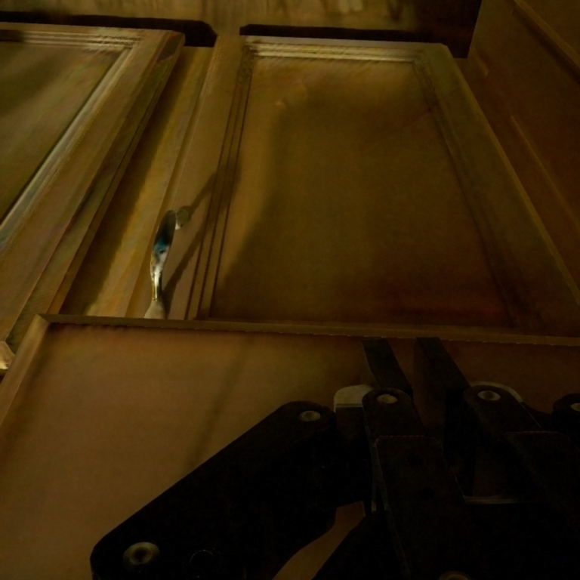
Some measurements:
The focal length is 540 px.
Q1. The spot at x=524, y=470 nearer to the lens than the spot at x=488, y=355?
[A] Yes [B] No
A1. [A]

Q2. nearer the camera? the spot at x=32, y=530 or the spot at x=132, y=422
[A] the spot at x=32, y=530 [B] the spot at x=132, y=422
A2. [A]

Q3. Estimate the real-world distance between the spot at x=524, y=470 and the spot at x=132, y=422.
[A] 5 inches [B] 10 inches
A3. [A]

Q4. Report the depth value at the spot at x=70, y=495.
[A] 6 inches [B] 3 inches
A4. [A]

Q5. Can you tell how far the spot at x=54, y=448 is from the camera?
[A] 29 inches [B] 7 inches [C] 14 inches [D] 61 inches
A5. [B]

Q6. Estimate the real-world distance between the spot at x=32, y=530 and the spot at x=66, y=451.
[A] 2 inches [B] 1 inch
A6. [B]

